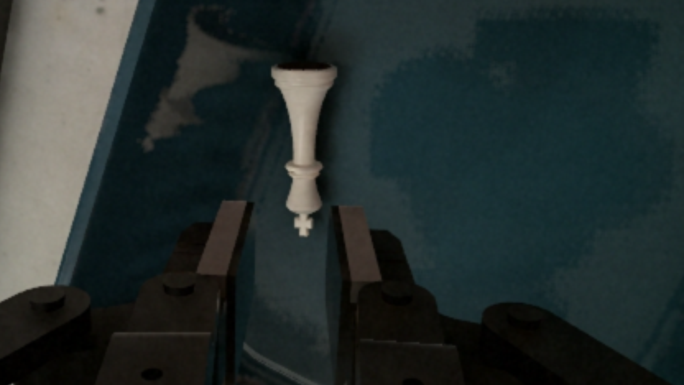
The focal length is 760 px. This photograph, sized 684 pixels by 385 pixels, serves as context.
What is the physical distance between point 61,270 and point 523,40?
133 millimetres

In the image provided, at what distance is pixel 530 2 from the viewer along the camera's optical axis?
0.664 ft

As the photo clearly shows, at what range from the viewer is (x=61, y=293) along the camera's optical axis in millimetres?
109

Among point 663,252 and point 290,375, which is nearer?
point 663,252

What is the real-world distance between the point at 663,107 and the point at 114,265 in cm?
14.9

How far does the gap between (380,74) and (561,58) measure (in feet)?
0.161

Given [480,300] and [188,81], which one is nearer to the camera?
[188,81]

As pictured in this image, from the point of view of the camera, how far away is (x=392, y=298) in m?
0.115

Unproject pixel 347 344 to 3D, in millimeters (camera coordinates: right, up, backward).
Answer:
(1, -25, -127)

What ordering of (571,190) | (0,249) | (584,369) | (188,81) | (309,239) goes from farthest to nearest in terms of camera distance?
(0,249)
(309,239)
(571,190)
(188,81)
(584,369)

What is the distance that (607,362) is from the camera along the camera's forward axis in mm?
104

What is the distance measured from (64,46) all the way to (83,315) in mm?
163

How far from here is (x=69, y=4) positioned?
0.796 ft

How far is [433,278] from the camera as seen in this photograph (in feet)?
0.736

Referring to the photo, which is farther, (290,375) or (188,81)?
(290,375)

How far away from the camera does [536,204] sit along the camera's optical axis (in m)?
0.212

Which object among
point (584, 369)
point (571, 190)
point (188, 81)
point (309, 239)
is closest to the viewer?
point (584, 369)

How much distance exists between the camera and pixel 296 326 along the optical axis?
239 mm

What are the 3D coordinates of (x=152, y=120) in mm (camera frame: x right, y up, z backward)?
(-46, 17, -182)

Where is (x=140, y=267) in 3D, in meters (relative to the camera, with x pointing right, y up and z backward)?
(-0.057, -0.021, -0.211)

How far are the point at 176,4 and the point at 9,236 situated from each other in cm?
14.0

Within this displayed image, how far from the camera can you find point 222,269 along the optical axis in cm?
12.5

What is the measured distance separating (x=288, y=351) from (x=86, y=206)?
0.299 feet
